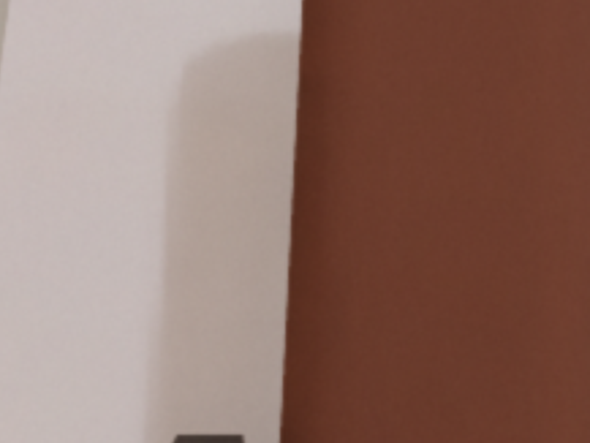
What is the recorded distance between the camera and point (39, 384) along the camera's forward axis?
5.98 inches

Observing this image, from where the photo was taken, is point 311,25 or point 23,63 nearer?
point 311,25

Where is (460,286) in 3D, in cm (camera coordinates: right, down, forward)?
(1.1, 0.4, 11.4)

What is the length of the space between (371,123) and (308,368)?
0.060 ft

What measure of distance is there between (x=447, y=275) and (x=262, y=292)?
4.1 centimetres

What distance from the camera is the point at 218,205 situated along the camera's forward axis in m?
0.158

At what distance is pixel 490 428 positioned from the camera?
0.360 feet

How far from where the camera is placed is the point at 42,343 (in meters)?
0.154

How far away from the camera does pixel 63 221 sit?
6.26 inches

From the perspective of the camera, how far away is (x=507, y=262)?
0.115m

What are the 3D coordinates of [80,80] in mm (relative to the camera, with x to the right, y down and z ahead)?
(-20, -13, 166)

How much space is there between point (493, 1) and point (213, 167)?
4.3 centimetres

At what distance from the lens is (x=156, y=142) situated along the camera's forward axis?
162 mm

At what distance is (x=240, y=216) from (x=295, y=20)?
0.021 m

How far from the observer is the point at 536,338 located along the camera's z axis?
0.112m

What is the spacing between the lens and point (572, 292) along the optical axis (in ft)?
0.372

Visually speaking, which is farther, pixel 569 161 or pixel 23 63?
pixel 23 63

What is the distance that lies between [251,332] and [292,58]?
28 mm

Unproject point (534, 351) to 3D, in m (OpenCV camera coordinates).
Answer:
(0.016, 0.009, 0.112)

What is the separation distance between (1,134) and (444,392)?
0.220ft
